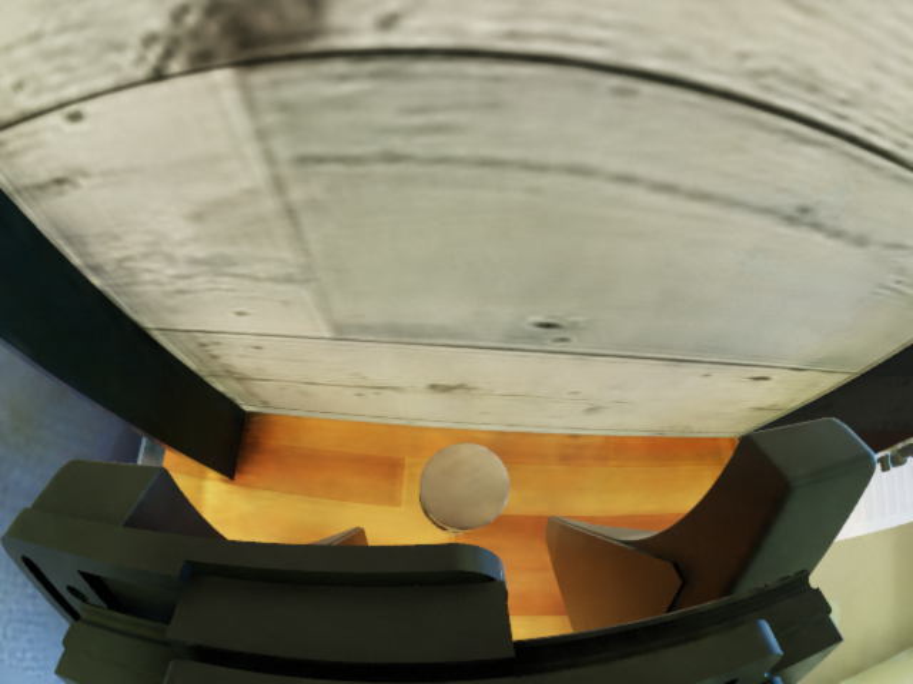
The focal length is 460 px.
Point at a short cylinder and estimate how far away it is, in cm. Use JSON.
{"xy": [460, 480], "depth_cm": 14.0}
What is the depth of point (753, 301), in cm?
11.7
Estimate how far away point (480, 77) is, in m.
0.065
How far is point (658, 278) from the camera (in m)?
0.113
